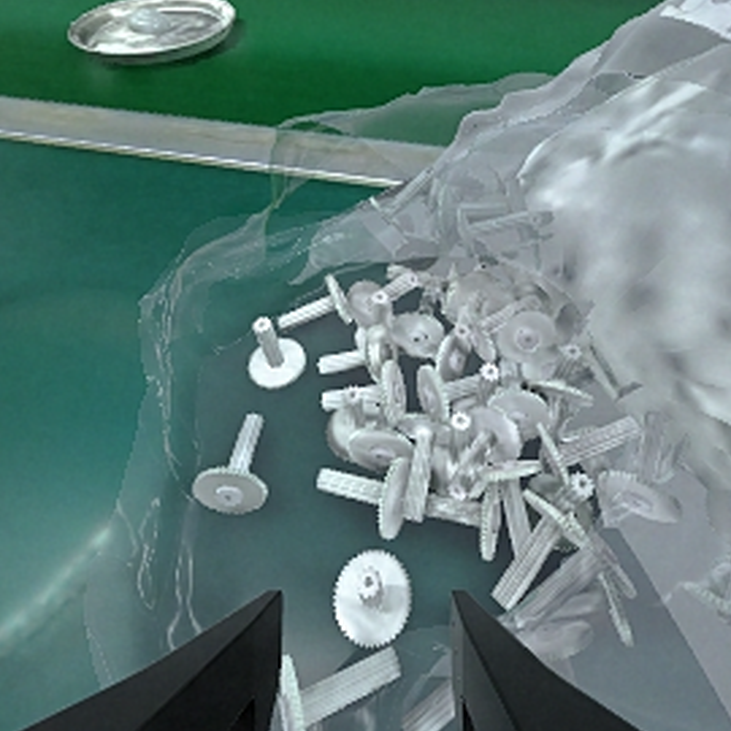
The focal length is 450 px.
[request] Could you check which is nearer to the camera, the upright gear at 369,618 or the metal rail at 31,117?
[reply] The upright gear
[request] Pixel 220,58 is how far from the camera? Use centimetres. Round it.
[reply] About 32 cm
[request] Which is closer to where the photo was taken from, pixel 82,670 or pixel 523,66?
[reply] Pixel 82,670
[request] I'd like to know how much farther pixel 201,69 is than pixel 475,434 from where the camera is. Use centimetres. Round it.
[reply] About 16 cm
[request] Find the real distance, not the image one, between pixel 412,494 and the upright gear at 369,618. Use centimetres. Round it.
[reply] About 3 cm
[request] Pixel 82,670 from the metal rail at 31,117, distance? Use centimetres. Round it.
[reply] About 30 cm
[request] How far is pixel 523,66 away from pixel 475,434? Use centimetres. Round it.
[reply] About 30 cm
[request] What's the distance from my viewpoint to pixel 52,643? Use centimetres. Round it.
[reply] About 15 cm
